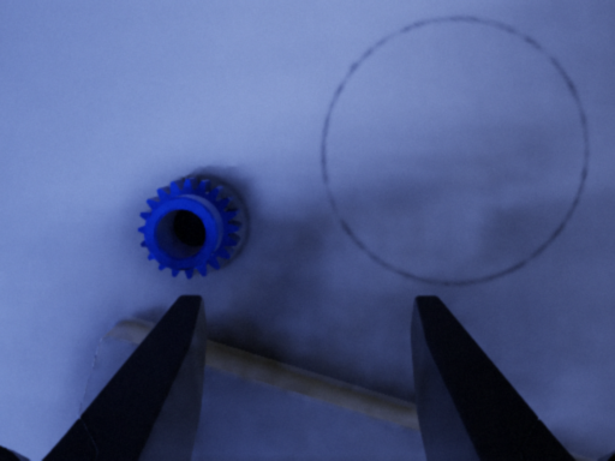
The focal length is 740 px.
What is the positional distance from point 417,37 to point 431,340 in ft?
0.27

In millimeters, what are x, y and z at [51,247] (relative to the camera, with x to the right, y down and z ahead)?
(-61, 4, 176)

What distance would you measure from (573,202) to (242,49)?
86 mm

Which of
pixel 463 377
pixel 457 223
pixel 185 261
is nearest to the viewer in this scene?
pixel 463 377

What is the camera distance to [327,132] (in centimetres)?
17.3

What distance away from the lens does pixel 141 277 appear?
0.18m

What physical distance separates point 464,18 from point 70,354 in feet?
0.40

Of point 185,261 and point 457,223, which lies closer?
point 185,261

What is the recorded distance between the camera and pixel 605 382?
179 mm

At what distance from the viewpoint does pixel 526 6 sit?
0.17 meters

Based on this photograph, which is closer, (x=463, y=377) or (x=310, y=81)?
(x=463, y=377)

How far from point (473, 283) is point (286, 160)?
2.11 inches

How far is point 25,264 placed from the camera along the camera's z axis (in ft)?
0.58

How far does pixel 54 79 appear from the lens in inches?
6.75

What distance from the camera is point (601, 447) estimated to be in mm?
181

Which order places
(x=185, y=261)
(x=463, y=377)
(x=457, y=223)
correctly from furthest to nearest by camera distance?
(x=457, y=223)
(x=185, y=261)
(x=463, y=377)

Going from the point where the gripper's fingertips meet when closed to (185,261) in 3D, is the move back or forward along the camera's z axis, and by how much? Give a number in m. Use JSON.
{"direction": "forward", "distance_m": 0.019}

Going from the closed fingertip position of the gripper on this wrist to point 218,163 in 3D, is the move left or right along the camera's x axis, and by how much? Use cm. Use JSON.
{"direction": "left", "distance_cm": 2.1}

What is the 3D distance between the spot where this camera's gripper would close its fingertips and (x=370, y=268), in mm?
43

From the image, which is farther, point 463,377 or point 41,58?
point 41,58

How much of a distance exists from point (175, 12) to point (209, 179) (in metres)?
0.04

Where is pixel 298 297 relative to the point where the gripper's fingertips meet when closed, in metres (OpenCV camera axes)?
(-0.002, 0.000, 0.040)

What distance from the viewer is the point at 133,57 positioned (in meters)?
0.17

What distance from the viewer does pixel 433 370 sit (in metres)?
0.12

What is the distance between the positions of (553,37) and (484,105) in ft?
0.07

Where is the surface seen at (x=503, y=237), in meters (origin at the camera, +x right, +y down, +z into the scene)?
(0.047, 0.002, 0.176)

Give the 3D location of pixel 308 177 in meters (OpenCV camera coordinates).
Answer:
(0.000, -0.013, 0.174)
